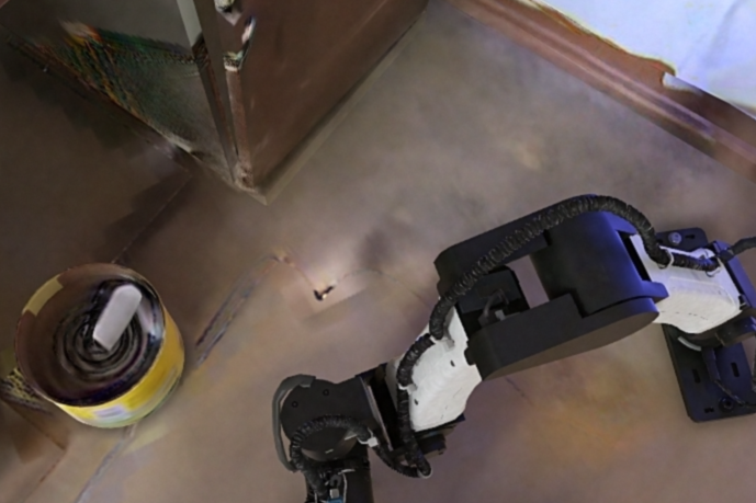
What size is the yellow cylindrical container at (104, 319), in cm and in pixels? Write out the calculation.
Real size ~ 16.2 cm
Opposite edges: (41, 286), (161, 405)
Size in the image = sqrt((161 - 41)**2 + (405 - 286)**2) = 169 px
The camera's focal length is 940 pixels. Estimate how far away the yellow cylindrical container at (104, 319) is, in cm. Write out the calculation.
Distance = focal length * real size / size in the image = 940 * 16.2 / 169 = 90.1 cm
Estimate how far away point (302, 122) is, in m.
0.985
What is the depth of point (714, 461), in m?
0.911
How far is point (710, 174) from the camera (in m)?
1.038
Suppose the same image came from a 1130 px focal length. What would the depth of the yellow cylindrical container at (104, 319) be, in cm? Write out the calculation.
Distance = focal length * real size / size in the image = 1130 * 16.2 / 169 = 108.3 cm
